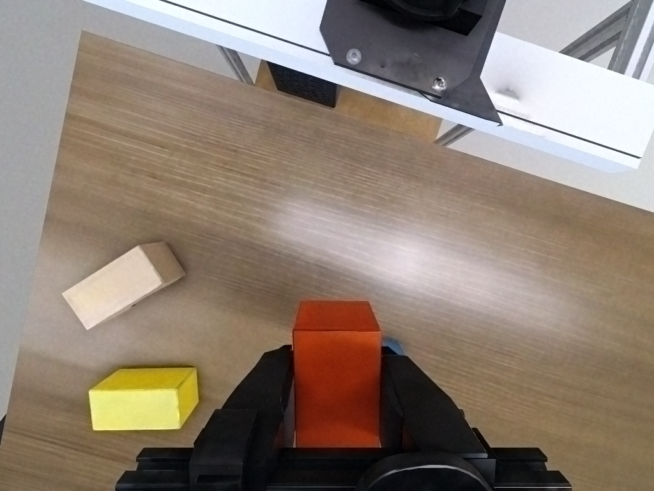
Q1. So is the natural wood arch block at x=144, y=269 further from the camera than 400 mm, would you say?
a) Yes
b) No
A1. b

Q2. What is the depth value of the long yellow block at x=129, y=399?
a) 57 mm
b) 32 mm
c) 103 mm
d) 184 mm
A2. d

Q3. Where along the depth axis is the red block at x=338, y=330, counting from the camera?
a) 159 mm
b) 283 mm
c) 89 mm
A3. c

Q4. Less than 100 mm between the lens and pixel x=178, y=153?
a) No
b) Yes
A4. a

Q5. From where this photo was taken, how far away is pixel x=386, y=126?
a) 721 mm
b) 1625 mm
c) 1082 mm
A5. a

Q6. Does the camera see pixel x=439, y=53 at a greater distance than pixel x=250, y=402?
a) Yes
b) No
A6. a

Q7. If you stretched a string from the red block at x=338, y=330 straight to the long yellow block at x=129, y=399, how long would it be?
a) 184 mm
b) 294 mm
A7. a

